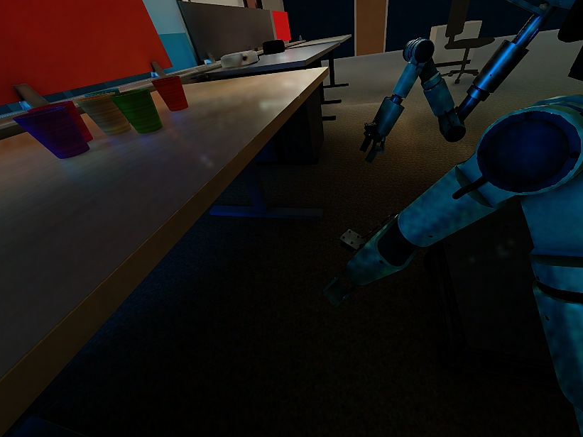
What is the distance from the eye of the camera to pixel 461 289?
478 mm

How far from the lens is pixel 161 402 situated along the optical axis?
79.4cm

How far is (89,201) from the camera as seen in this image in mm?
321

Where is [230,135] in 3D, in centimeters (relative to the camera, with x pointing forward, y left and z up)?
(44.1, 11.1, 16.1)

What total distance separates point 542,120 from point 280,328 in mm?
929

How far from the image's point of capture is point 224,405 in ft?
2.44

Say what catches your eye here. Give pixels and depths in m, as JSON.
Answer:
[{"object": "purple plastic cup", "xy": [52, 122], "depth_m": 0.457}, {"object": "pale rounded container", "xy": [239, 60], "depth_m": 1.474}, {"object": "orange-red plastic cup", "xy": [174, 98], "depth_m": 0.692}, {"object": "green plastic cup", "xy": [130, 101], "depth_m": 0.504}]

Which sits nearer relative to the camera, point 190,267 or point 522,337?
point 522,337

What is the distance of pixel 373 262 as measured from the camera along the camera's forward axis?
248 millimetres

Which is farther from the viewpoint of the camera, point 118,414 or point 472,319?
point 118,414

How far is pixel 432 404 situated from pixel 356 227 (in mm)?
778

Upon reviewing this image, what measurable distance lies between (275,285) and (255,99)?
0.76 m

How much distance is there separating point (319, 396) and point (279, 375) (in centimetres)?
14.8

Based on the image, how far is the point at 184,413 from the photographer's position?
0.75 meters

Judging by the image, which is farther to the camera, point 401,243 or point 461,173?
point 401,243

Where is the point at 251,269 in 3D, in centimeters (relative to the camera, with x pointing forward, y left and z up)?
(114.4, 18.5, -25.4)

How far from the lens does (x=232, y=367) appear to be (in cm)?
82.2

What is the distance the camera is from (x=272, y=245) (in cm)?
124.3
